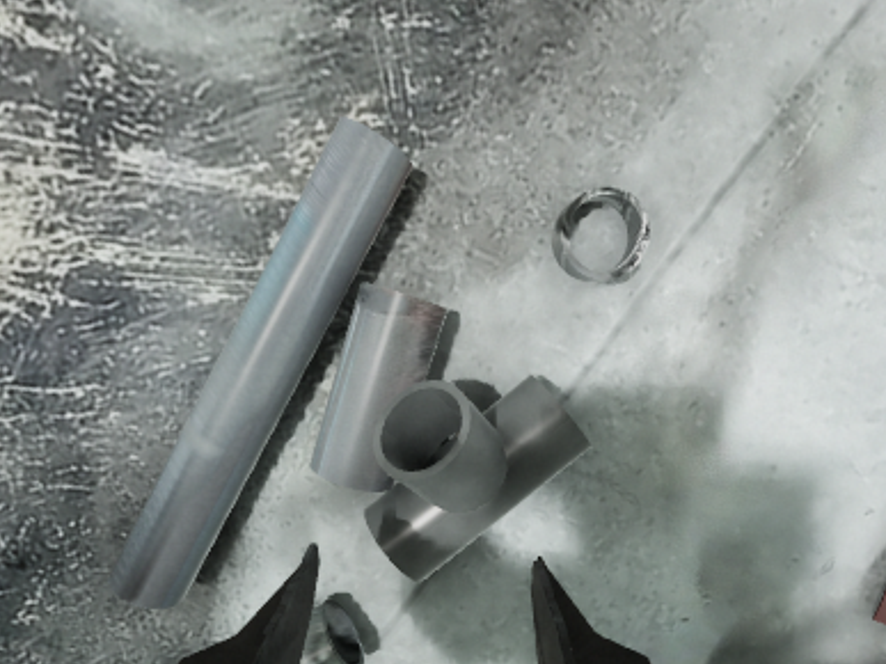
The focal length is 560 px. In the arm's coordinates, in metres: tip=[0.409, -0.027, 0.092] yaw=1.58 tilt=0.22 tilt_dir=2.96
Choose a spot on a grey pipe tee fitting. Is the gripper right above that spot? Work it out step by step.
Grey pipe tee fitting: at (504, 465)
Spot straight below the gripper: (422, 507)
Gap right in the image: about 0.022 m
Gap up in the image: about 0.012 m
Image right, in the arm's axes = (cos(yaw), sin(yaw)) = (cos(1.58), sin(1.58)) = (-0.009, 1.000)
Image up, in the arm's axes = (-sin(yaw), cos(yaw)) = (-1.000, -0.009)
Move = gap right * image right + gap up * image up = 0.022 * (-0.009, 1.000) + 0.012 * (-1.000, -0.009) = (-0.012, 0.022) m
Goal = tip + move = (0.409, -0.027) + (-0.012, 0.022) = (0.397, -0.005) m
Length of the move = sqrt((-0.012)^2 + 0.022^2) = 0.025 m
Lined up (within 0.02 m)? 0.025 >= 0.02, so no
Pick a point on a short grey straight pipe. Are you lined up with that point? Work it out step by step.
Short grey straight pipe: at (404, 346)
Spot straight below the gripper: (422, 507)
Gap right in the image: about -0.005 m
Gap up in the image: about 0.043 m
Image right, in the arm's axes = (cos(yaw), sin(yaw)) = (cos(1.58), sin(1.58)) = (-0.009, 1.000)
Image up, in the arm's axes = (-sin(yaw), cos(yaw)) = (-1.000, -0.009)
Move = gap right * image right + gap up * image up = -0.005 * (-0.009, 1.000) + 0.043 * (-1.000, -0.009) = (-0.043, -0.005) m
Goal = tip + move = (0.409, -0.027) + (-0.043, -0.005) = (0.366, -0.032) m
Length of the move = sqrt((-0.043)^2 + (-0.005)^2) = 0.043 m
Lined up (within 0.02 m)? 0.043 >= 0.02, so no
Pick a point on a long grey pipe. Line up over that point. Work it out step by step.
Long grey pipe: at (223, 424)
Spot straight below the gripper: (422, 507)
Gap right in the image: about -0.053 m
Gap up in the image: about 0.022 m
Image right, in the arm's axes = (cos(yaw), sin(yaw)) = (cos(1.58), sin(1.58)) = (-0.009, 1.000)
Image up, in the arm's axes = (-sin(yaw), cos(yaw)) = (-1.000, -0.009)
Move = gap right * image right + gap up * image up = -0.053 * (-0.009, 1.000) + 0.022 * (-1.000, -0.009) = (-0.022, -0.053) m
Goal = tip + move = (0.409, -0.027) + (-0.022, -0.053) = (0.387, -0.080) m
Length of the move = sqrt((-0.022)^2 + (-0.053)^2) = 0.057 m
Lined up to begin with (within 0.02 m)? 0.057 >= 0.02, so no
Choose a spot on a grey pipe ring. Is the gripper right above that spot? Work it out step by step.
Grey pipe ring: at (637, 230)
Spot straight below the gripper: (422, 507)
Gap right in the image: about 0.062 m
Gap up in the image: about 0.074 m
Image right, in the arm's axes = (cos(yaw), sin(yaw)) = (cos(1.58), sin(1.58)) = (-0.009, 1.000)
Image up, in the arm's axes = (-sin(yaw), cos(yaw)) = (-1.000, -0.009)
Move = gap right * image right + gap up * image up = 0.062 * (-0.009, 1.000) + 0.074 * (-1.000, -0.009) = (-0.075, 0.061) m
Goal = tip + move = (0.409, -0.027) + (-0.075, 0.061) = (0.334, 0.034) m
Length of the move = sqrt((-0.075)^2 + 0.061^2) = 0.097 m
Lined up (within 0.02 m)? 0.097 >= 0.02, so no
